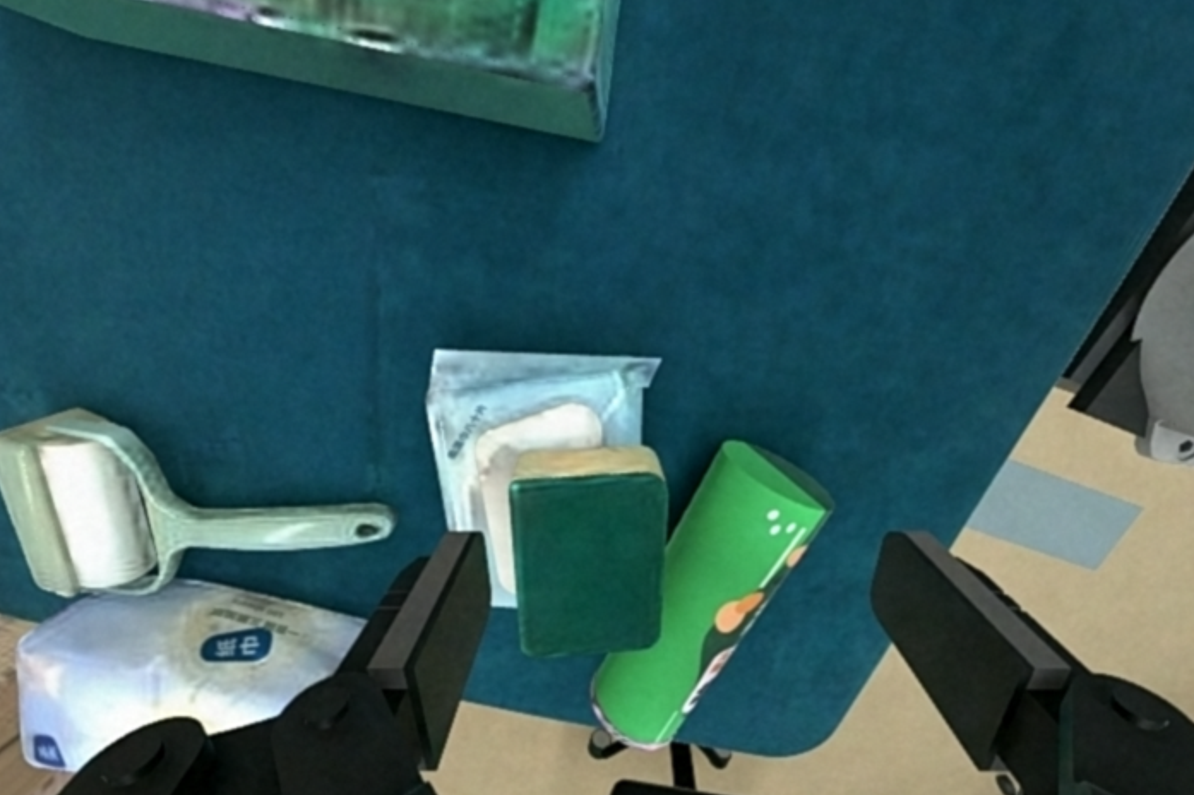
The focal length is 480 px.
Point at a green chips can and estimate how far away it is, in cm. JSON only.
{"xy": [742, 526], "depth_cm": 25.4}
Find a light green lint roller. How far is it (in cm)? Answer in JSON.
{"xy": [96, 520], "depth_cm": 28.5}
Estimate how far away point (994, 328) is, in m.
0.280
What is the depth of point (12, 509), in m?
0.271
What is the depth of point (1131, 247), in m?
0.263
